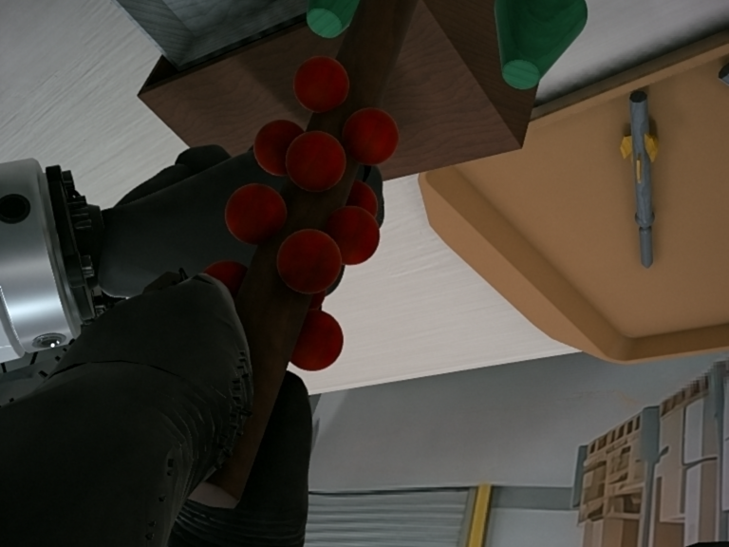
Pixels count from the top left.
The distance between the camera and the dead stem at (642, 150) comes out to 54 cm.
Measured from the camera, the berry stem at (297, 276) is 11 cm away.
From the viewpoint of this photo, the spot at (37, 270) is 32 cm away.
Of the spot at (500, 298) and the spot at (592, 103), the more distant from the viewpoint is the spot at (500, 298).
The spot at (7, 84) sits 72 cm from the camera.
